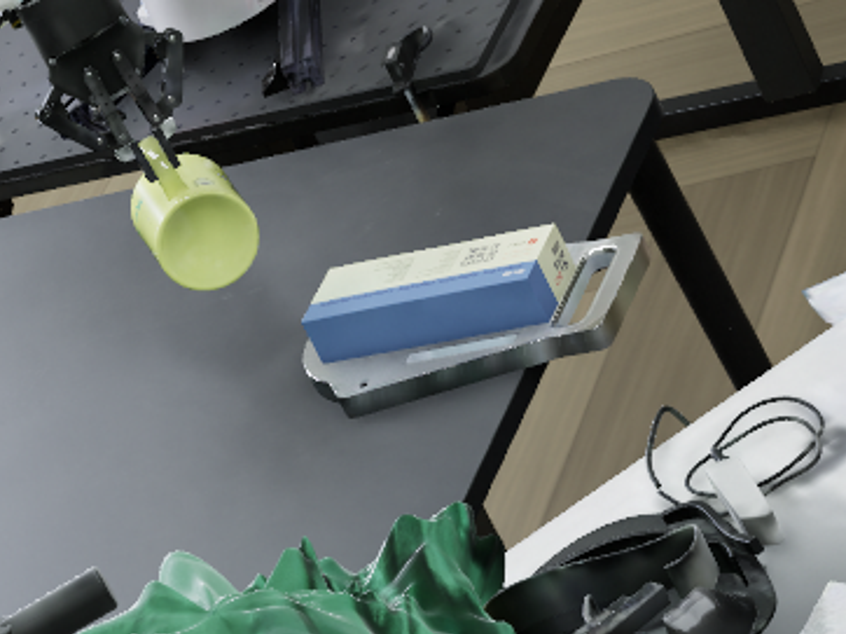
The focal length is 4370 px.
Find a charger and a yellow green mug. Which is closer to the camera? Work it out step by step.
Charger: pixel (737, 483), depth ≈ 305.5 cm
Yellow green mug: pixel (192, 239), depth ≈ 346.3 cm
Compare the depths: 305.5 < 346.3
Closer: charger
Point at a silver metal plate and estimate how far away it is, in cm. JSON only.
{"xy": [407, 370], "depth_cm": 336.7}
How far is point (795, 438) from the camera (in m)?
3.120
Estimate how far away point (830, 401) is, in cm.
313.9
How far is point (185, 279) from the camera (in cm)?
347.4
